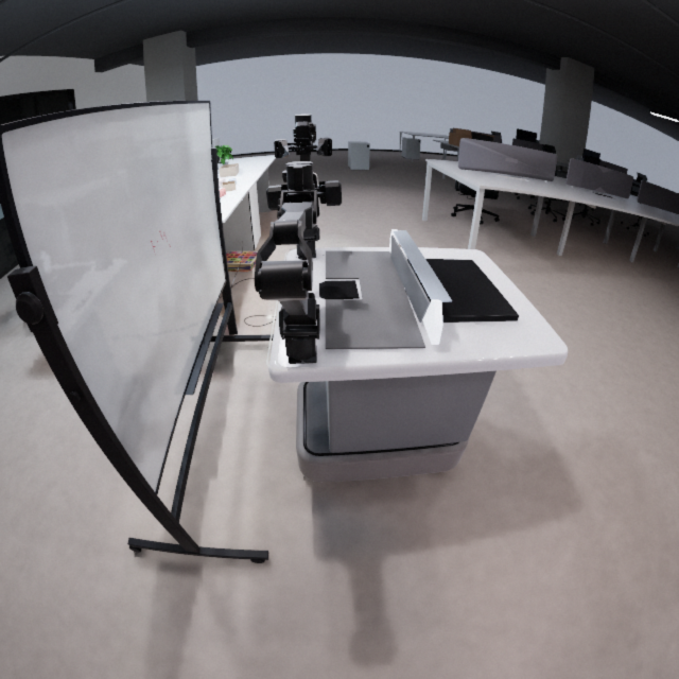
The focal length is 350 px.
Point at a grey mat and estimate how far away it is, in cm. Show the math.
Position in the image: (373, 319)
Edges: (325, 299), (408, 299)
Size in pixels = 408 − 325 = 83 px
Real size ≈ 24.2 cm
Distance from the camera = focal length × real size / size in pixels = 350 × 24.2 / 83 = 102.0 cm
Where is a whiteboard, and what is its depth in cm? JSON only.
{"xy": [125, 282], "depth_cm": 70.7}
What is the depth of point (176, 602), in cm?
88.7
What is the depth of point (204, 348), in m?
1.305
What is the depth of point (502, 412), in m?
1.609
